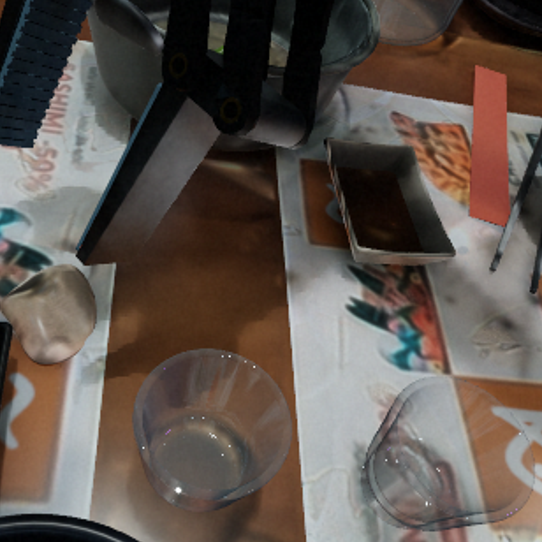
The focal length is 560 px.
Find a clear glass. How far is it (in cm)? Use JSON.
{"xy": [433, 430], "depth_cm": 23.4}
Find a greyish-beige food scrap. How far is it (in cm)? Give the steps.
Position in the image: (51, 329)
Edge pixels: (17, 337), (92, 292)
Size in the image = √((92 - 17)² + (337 - 292)²) = 87 px
Real size ≈ 4.0 cm
Depth = focal length · real size / size in the image = 560 · 4.0 / 87 = 25.7 cm
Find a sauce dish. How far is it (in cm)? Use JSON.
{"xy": [400, 194], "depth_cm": 33.2}
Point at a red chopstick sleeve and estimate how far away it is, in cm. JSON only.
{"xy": [488, 90], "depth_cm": 44.3}
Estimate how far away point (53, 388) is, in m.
0.239
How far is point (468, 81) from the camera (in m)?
0.456
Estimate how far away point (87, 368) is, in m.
0.246
